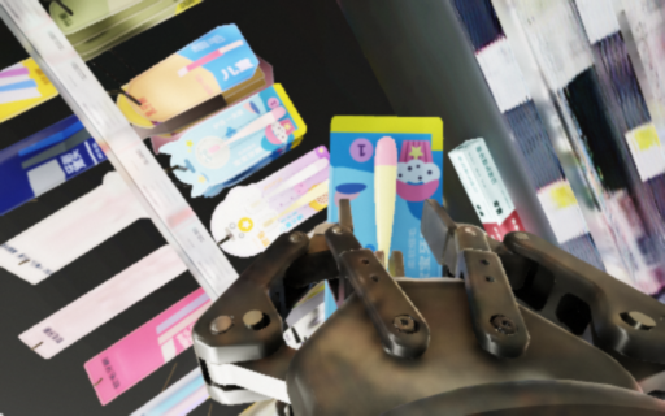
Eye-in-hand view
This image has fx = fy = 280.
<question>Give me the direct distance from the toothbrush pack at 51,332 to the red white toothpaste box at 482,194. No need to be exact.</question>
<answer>Around 0.69 m</answer>
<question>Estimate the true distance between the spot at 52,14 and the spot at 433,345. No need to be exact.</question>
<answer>Around 0.55 m</answer>
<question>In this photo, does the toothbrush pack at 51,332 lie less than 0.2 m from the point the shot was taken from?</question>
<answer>No</answer>
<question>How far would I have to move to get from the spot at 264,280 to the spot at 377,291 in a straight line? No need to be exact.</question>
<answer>Around 0.04 m</answer>
